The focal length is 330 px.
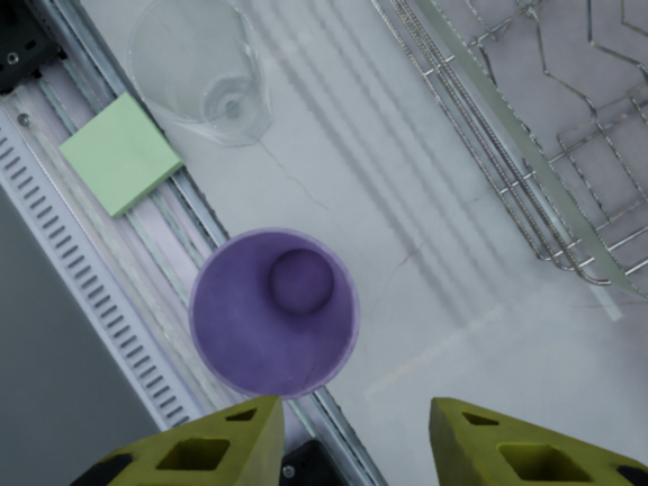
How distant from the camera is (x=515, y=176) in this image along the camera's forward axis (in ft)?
0.667

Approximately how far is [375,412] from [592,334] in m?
0.196

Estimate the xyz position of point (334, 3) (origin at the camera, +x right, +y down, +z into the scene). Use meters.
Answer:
(0.009, -0.208, 0.290)

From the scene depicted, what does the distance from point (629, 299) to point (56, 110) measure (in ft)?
1.745

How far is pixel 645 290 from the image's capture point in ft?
0.928

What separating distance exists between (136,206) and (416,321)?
0.890 feet

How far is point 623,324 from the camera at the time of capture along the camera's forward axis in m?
0.284

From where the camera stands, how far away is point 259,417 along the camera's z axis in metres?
0.071

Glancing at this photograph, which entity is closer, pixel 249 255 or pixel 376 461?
pixel 249 255

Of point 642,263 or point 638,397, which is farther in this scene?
point 638,397

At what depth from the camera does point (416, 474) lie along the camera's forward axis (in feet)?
0.963

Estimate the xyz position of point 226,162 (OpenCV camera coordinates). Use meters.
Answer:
(-0.087, -0.072, 0.297)

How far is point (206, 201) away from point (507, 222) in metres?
0.270

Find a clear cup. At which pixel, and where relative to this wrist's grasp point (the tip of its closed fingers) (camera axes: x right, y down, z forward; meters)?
(219,44), offset (-0.086, -0.192, 0.161)

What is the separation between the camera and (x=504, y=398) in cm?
28.9

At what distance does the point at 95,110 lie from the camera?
30.3 centimetres

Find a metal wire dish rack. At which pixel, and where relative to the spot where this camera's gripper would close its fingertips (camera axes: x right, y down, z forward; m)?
(429, 7), offset (0.048, -0.170, 0.091)

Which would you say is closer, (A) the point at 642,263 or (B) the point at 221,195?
(A) the point at 642,263

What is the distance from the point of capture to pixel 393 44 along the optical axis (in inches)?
11.37

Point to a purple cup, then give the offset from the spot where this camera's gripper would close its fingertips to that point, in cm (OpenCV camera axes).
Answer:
[269, 313], offset (-5.2, 1.3, 17.8)
